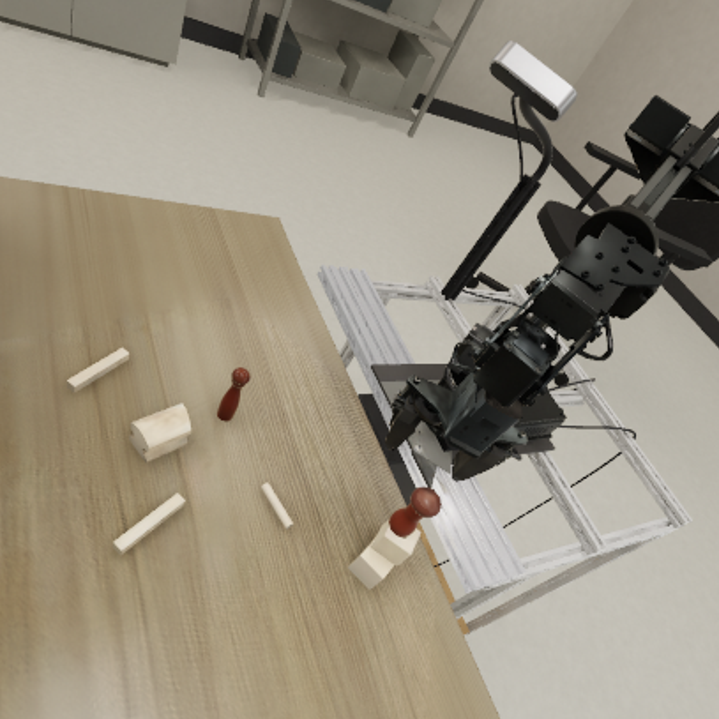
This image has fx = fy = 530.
* **measured depth of the wooden block seen at 152,430 (inches):** 18.4
* **camera range to the dark red wooden peg seen at 423,502 (inches):** 17.3
* **measured depth of point 401,476 (inches):** 40.0
* **point 15,301 observed depth (inches):** 21.0
* **point 280,571 depth value (inches):** 18.2
* **3D dist the dark red wooden peg seen at 423,502 to the wooden block seen at 152,430 (inches):** 9.8
* **range to point 214,458 (inches):** 20.1
